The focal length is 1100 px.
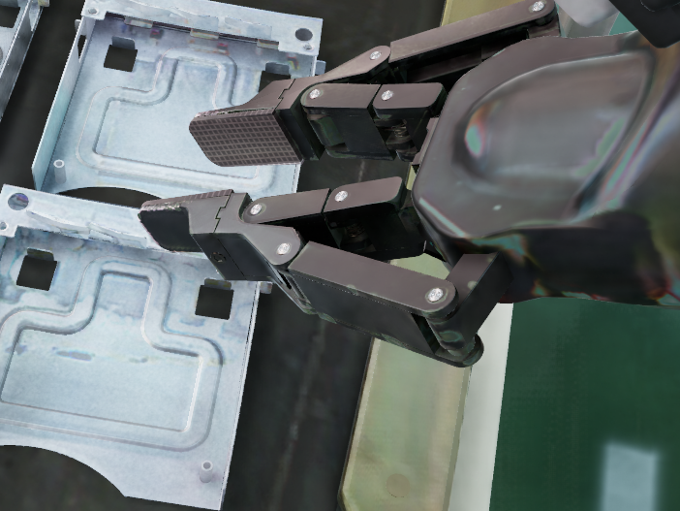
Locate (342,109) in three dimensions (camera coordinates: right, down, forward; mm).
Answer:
(1, -43, 327)

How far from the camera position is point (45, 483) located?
397 millimetres

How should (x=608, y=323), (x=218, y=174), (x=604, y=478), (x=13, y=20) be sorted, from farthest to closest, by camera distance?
(x=608, y=323) → (x=604, y=478) → (x=13, y=20) → (x=218, y=174)

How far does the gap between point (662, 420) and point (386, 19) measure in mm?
973

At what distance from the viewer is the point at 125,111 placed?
497mm

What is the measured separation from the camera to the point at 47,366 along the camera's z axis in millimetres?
421

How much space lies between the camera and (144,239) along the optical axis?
42.5 centimetres

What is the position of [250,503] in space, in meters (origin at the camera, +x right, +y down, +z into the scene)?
(-0.033, 0.092, 0.405)

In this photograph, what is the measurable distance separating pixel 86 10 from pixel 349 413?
0.724 ft

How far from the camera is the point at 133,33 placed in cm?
52.4

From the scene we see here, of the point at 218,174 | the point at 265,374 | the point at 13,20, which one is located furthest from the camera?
the point at 13,20

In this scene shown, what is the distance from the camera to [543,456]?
52.67 inches

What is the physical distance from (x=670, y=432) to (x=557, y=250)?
119.9 centimetres

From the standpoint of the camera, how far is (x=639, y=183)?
0.24 metres

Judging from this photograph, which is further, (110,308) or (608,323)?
(608,323)

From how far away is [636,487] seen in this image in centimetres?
133.5

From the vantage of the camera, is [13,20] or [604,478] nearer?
[13,20]

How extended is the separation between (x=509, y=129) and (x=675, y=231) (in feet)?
0.17

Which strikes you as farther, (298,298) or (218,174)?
(218,174)

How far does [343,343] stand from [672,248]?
0.22 m

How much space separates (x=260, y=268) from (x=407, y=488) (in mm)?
133

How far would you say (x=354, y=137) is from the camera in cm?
33.5

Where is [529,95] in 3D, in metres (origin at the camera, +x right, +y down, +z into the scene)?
(0.047, -0.040, 0.278)
